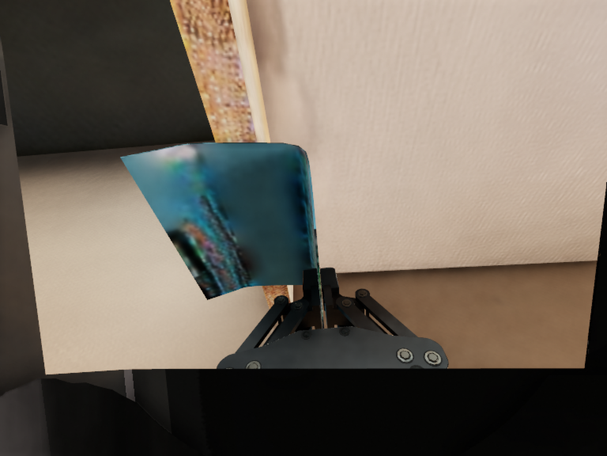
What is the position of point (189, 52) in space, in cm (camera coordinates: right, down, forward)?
(-4.0, -6.1, 10.5)

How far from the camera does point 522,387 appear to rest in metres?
0.02

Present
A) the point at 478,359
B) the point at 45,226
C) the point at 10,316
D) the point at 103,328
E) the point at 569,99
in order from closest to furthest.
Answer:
the point at 10,316, the point at 569,99, the point at 478,359, the point at 103,328, the point at 45,226

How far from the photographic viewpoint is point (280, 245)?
0.18 metres

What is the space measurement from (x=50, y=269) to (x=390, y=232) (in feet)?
1.11

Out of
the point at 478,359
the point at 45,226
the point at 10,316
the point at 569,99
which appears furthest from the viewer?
the point at 45,226

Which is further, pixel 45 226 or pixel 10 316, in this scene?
pixel 45 226

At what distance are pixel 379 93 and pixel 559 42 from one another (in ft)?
0.27

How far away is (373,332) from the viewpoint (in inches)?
4.97

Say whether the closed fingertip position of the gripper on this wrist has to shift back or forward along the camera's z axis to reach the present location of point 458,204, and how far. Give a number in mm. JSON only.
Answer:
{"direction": "forward", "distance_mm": 26}

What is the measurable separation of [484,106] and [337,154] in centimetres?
8.1

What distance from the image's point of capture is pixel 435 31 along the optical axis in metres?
0.13

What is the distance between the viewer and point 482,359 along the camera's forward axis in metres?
0.21

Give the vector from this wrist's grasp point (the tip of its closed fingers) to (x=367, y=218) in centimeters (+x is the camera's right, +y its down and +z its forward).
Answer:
(3.7, -3.2, 3.6)

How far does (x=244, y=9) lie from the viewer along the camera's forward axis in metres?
0.12

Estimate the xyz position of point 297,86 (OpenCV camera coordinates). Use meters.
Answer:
(-0.003, -0.070, 0.149)

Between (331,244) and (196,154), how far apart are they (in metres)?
0.14

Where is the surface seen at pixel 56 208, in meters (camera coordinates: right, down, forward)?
(-0.323, -0.025, 0.390)

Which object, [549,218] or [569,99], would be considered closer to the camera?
[569,99]

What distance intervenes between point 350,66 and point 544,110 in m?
0.11

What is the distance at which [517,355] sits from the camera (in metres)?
0.21

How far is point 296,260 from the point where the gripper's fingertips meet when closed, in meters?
0.02

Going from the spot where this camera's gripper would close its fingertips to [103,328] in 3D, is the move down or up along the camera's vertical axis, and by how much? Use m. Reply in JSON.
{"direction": "down", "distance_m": 0.059}

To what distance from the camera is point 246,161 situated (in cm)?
13.7

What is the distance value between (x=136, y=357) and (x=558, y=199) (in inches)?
12.91

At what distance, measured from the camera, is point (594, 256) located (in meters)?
0.25

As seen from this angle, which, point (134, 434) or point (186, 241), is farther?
point (186, 241)
